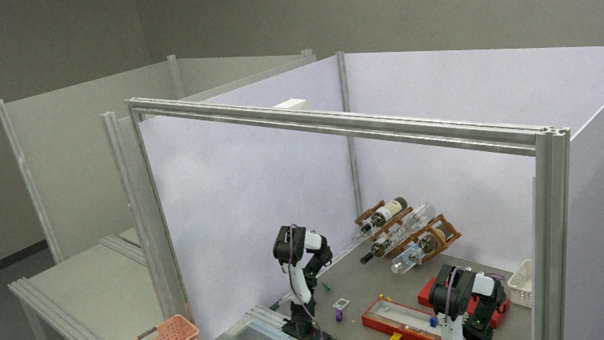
Report the depth value at the clear glass bottle at (418, 219). (in meters) Reply in plain English. -> Maybe 2.13m.
For the log: distance between the spot at (425, 295) and the clear glass bottle at (418, 219), in meters? Reply in plain English. -> My estimate is 0.32m.
Tell me: the spot at (469, 287) or the dark green wine bottle at (381, 213), which is nearer the camera? Reply in plain English. -> Pretty sure it's the spot at (469, 287).
Depth reading at the pink basket at (179, 326), in meters? Reply in plain English. -> Close to 1.99m.
How far does the camera sit from the spot at (425, 295), in meters? Reply in plain English. -> It's roughly 1.97m from the lens.
What's the z-distance of the spot at (541, 173) from the camera, in meters? Reply in plain English. -> About 0.80m from the camera.
please estimate depth for the spot at (349, 281)
(in meters) Reply in plain English. -> Roughly 2.22m from the viewpoint.
Taking the spot at (407, 320) as the reference, how far behind it is the spot at (340, 84) in depth, in meters? Reply in plain English. -> 0.45m.
